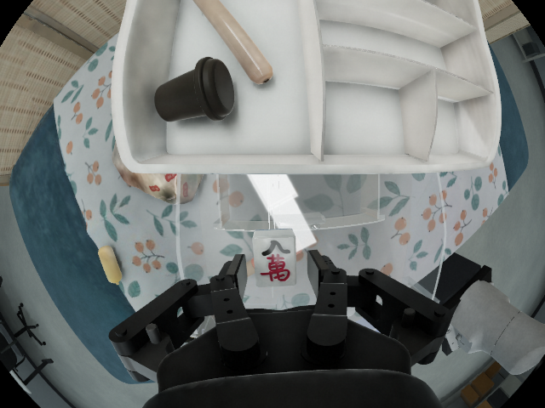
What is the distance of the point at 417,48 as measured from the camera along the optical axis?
3.78 inches

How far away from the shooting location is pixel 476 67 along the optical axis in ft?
0.24

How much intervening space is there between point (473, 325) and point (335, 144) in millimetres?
498

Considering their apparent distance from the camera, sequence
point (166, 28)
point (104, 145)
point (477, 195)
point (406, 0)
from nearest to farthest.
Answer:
1. point (406, 0)
2. point (166, 28)
3. point (104, 145)
4. point (477, 195)

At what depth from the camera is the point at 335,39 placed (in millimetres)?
97

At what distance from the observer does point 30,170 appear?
0.29m

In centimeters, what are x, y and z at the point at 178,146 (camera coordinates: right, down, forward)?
(-5.0, -3.0, 10.5)

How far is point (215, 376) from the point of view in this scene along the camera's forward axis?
47 mm

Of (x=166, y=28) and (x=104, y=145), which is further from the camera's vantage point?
(x=104, y=145)

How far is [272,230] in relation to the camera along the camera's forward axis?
171 mm

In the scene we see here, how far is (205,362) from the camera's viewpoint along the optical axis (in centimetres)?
5.3

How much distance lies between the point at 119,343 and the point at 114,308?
42.5 centimetres

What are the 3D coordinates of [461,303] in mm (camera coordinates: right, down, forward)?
(412, 217, 311)

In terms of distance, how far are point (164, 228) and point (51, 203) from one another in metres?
0.32

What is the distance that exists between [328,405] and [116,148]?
365 millimetres

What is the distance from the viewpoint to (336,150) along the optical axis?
0.348ft

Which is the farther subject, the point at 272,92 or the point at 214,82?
the point at 272,92
